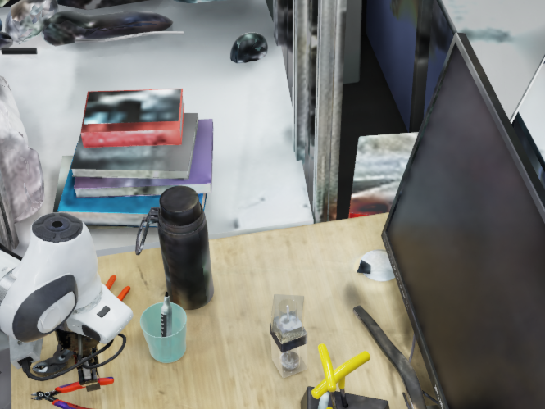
Need depth of the grey book seen at (154, 163) from the camera. Report lengths in metres.
The camera is 2.07 metres from the grey book seen at (154, 163).
Find which of the spot at pixel (389, 127) and the red book seen at (158, 110) lies farther from the camera.
Looks like the spot at pixel (389, 127).
What's the as-the-crow-flies distance from the grey book seen at (154, 163) to the small cutting pliers seen at (73, 407)? Report lengths in metres.
~0.56 metres
In the actual world, the red book seen at (158, 110) is how far from the spot at pixel (295, 334)? Report lengths in metres.
My estimate is 0.61 metres.
Kindly provide the distance between the spot at pixel (379, 325) and the spot at pixel (476, 241). Report lengths in metres.
I get 0.36 metres.
